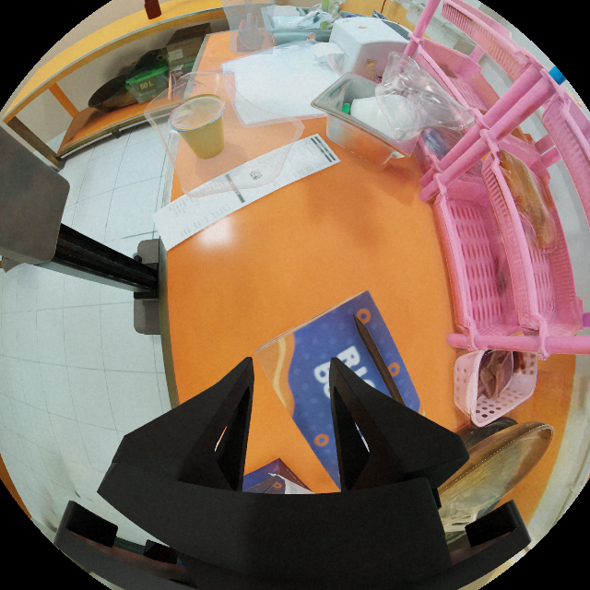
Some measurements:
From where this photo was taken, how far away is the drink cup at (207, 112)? 27.0 cm
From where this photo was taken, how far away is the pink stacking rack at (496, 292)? 37.0 cm
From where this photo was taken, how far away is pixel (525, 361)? 31.8 cm
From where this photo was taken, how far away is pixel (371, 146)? 33.4 cm
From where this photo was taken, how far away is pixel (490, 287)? 37.0 cm
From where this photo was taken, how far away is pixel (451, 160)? 29.8 cm
